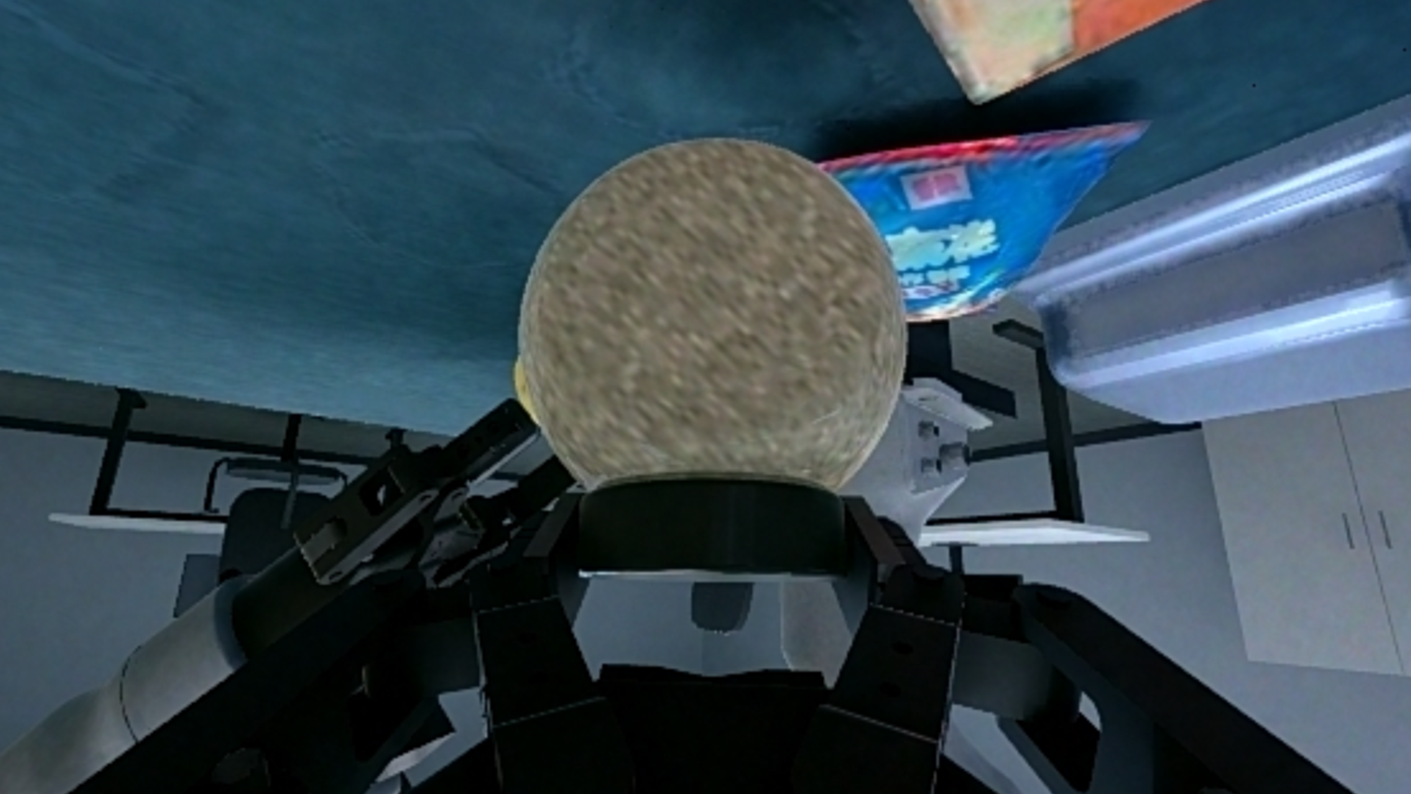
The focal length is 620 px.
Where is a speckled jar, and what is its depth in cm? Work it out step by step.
Location: (771, 274)
Opposite edges: (520, 312), (905, 316)
Apparent size = √((905 - 520)² + (316 - 312)²) = 385 px
Actual size ≈ 8.1 cm
Distance from the camera = focal length · actual size / apparent size = 620 · 8.1 / 385 = 13.0 cm
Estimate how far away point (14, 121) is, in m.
0.253
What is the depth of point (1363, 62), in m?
0.207
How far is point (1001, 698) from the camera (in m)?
0.101
